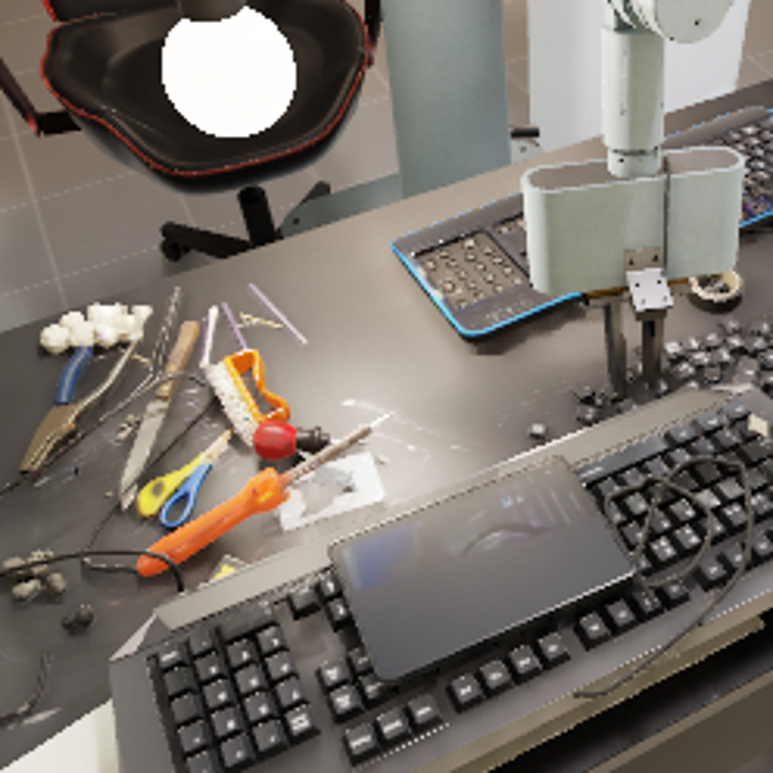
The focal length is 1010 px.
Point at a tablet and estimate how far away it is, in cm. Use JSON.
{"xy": [550, 559], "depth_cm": 62.4}
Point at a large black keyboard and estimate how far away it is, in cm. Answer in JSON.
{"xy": [204, 693], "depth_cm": 57.9}
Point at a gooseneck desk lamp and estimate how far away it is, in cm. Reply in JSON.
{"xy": [213, 42], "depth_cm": 65.3}
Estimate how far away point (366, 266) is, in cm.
96.1
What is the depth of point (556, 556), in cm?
62.5
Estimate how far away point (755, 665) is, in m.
0.686
